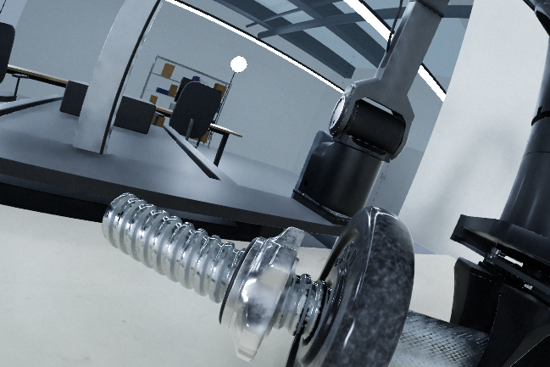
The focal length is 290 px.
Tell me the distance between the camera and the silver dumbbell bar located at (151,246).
9.5 centimetres
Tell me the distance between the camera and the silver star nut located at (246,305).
8.3 centimetres
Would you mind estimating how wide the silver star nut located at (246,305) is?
1.8 centimetres
